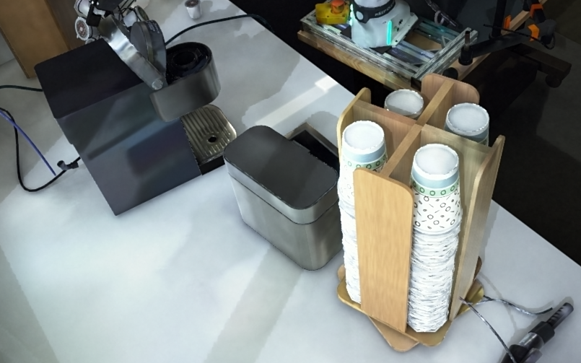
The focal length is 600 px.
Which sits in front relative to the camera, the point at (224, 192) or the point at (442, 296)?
point at (442, 296)
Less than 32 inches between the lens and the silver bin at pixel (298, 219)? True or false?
False
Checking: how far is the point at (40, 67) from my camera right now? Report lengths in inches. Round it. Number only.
50
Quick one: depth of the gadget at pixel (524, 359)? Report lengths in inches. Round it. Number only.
41
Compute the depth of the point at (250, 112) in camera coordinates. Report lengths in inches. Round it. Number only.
62
